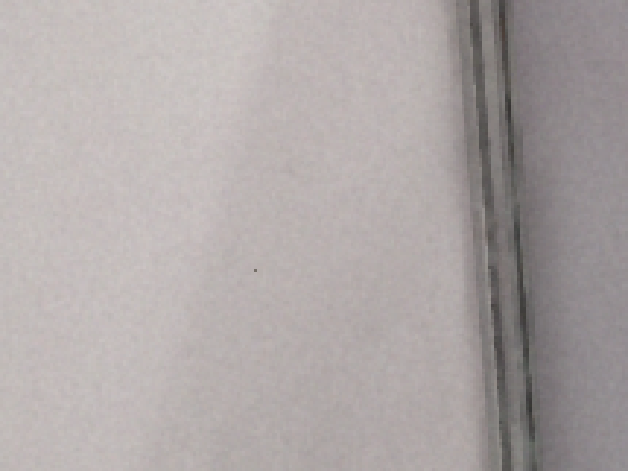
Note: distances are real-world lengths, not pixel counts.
Determine the distance from the spot at pixel [480, 65] to the spot at pixel [509, 65].
0.02 m

Report the point-to-point distance between the spot at pixel [515, 217] and the spot at pixel [512, 171].
A) 0.04 m
B) 0.08 m
A

How far does the camera sit from the spot at pixel [480, 65]?
A) 12.81 m
B) 6.61 m
C) 3.41 m
C

Depth to the spot at pixel [521, 247], please.
A) 3.49 m
B) 1.14 m
C) 6.08 m
D) 2.00 m
A

